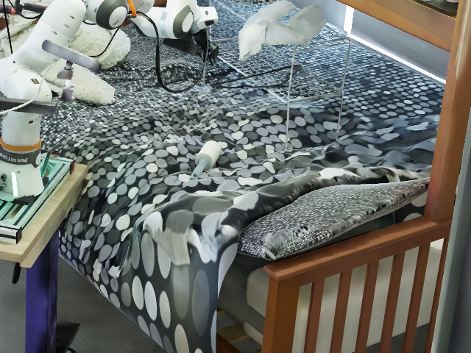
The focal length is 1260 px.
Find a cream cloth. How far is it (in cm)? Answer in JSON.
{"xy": [294, 34], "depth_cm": 414.7}
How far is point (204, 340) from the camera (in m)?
3.458
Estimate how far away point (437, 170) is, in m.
3.502
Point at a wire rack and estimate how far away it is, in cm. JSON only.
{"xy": [323, 96], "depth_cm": 432.5}
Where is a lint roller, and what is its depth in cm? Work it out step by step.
Pixel: (209, 151)
Endpoints: (196, 156), (211, 167)
Apparent span = √((211 − 196)² + (167 − 156)²) = 19 px
Physical span ≈ 6.1 cm
Distance from the camera = focal length × physical span ÷ apparent span = 1260 × 6.1 ÷ 19 = 404.5 cm
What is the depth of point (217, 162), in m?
4.146
